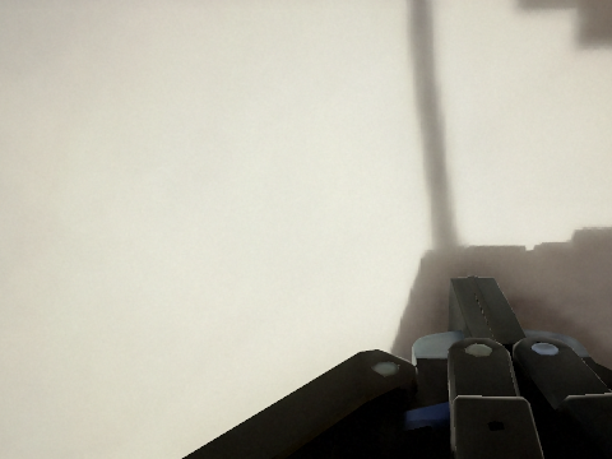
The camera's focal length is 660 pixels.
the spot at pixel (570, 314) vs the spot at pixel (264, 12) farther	the spot at pixel (264, 12)
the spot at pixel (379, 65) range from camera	0.22 m
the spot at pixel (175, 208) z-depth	0.20 m
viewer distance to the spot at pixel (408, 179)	0.20 m
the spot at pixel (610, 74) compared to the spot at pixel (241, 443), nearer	the spot at pixel (241, 443)
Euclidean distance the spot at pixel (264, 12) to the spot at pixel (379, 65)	0.05 m
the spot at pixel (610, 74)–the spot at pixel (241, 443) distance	0.18 m
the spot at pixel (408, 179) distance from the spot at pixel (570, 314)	0.06 m
